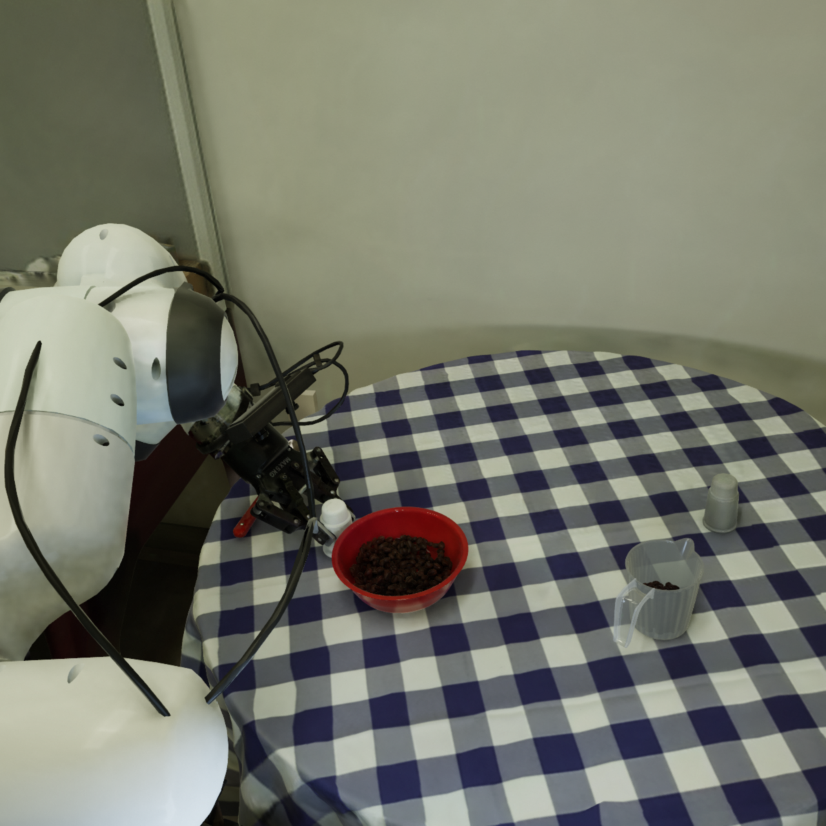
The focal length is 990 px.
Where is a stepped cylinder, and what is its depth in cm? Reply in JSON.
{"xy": [726, 499], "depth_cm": 121.2}
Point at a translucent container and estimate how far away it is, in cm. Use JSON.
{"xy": [677, 608], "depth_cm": 106.5}
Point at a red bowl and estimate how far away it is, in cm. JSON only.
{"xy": [352, 537], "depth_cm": 121.7}
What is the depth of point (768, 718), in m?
1.005
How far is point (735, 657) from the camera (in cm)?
107.3
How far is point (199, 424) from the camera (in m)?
1.217
